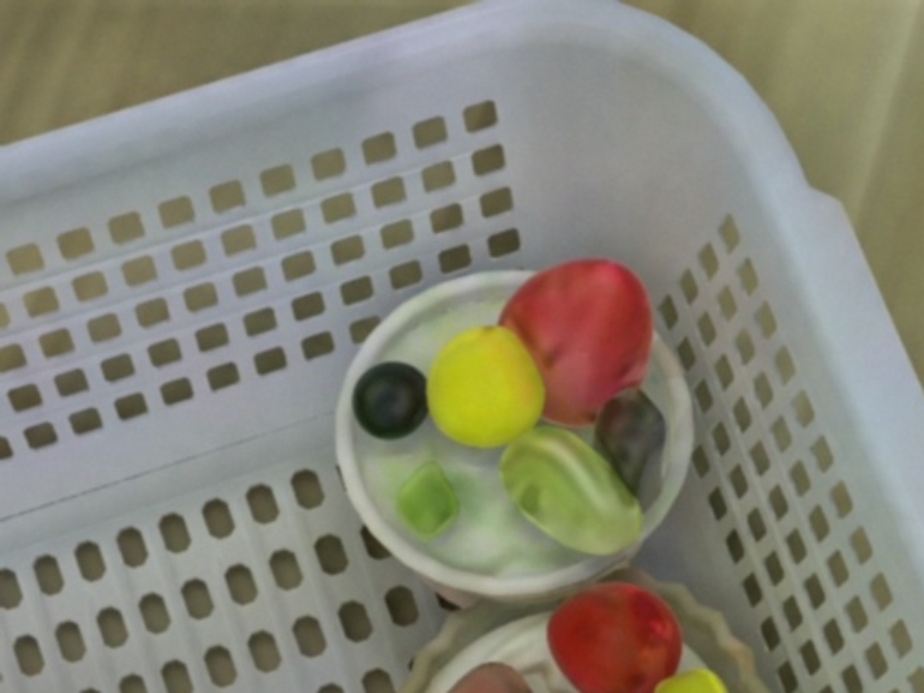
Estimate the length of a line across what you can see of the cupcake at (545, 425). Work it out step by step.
Real size ≈ 7.1 cm
Endpoints: (347, 492), (683, 380)
Size in pixels = sqrt((683 - 347)^2 + (492 - 380)^2) = 354 px
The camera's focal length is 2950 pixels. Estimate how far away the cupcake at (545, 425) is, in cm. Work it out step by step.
Depth = focal length * real size / size in pixels = 2950 * 7.1 / 354 = 59.2 cm
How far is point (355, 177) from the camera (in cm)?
57.7
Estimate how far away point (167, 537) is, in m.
0.635
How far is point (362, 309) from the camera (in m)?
0.606
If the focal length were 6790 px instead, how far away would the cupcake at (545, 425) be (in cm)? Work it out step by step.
Depth = focal length * real size / size in pixels = 6790 * 7.1 / 354 = 136.2 cm
